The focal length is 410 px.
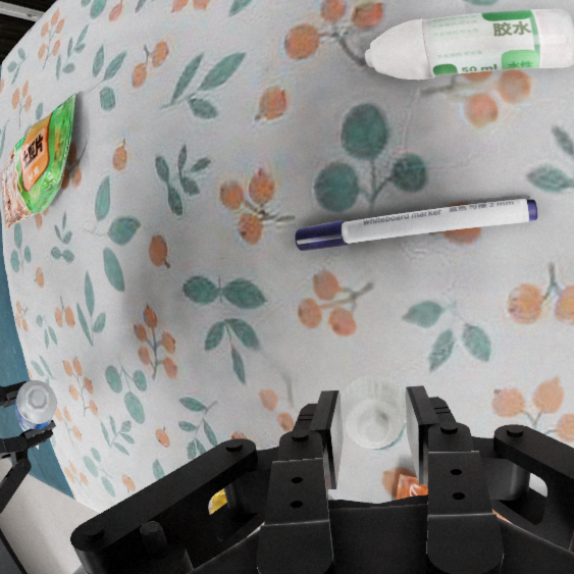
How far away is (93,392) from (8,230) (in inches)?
10.46

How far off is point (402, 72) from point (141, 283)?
0.272m

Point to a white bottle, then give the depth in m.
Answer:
[507,46], 0.159 m

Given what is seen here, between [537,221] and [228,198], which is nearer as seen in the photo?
[537,221]

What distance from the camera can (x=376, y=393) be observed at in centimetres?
14.1

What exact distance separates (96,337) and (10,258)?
22.8 centimetres

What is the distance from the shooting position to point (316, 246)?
248 millimetres

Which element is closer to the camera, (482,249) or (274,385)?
(482,249)

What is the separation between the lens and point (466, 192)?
0.699 feet

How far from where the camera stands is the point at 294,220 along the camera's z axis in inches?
10.62

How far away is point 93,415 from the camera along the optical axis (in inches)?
17.67

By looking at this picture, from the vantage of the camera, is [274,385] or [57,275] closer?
[274,385]

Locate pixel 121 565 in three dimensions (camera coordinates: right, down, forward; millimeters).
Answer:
(-38, 56, 68)

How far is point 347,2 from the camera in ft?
0.740

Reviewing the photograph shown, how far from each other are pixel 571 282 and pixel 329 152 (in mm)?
166

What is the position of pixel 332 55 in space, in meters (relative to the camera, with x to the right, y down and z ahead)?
(0.023, -0.150, 0.236)

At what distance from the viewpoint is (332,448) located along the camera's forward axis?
11.9 cm

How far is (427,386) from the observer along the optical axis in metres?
0.244
